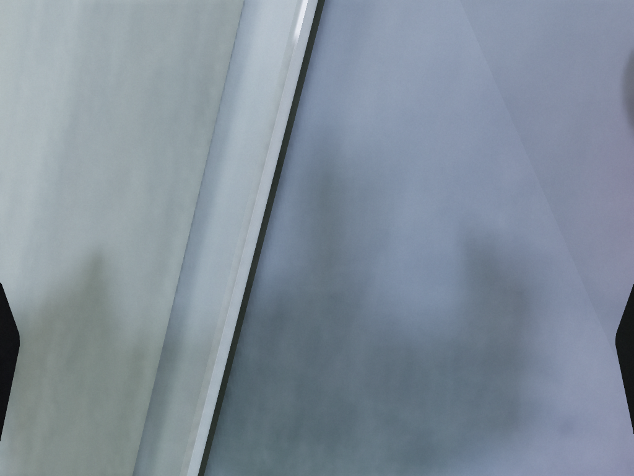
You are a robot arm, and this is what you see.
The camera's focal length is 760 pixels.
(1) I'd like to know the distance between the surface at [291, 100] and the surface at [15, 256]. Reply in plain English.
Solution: I get 11.5 cm.
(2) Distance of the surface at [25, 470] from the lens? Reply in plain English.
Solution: 18.8 cm or so.
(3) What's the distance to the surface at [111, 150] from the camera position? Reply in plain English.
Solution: It's roughly 17.6 cm from the lens.
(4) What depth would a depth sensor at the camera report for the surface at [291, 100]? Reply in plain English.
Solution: 25.7 cm or so.
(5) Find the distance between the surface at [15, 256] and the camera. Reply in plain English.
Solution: 17.3 cm from the camera.
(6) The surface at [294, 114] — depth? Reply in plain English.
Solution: It's about 27.0 cm away.
